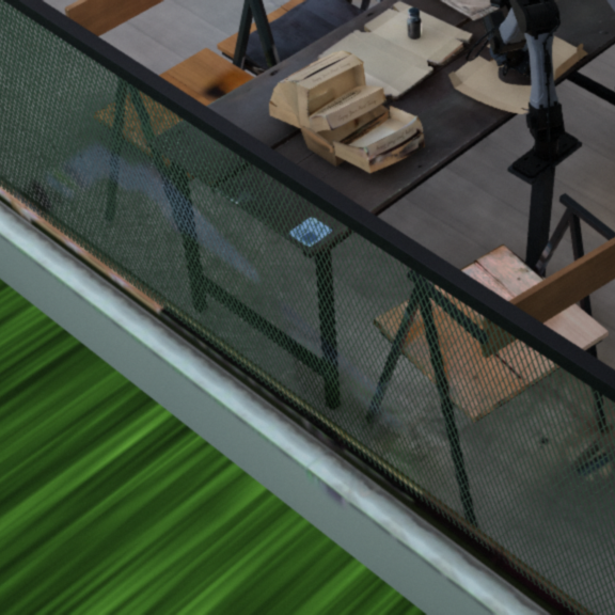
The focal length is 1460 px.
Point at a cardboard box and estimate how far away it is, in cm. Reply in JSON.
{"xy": [357, 114], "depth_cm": 371.8}
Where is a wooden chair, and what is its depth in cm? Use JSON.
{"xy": [587, 278], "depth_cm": 345.2}
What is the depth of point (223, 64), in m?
4.426
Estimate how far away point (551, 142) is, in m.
3.741
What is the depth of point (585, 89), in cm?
489.3
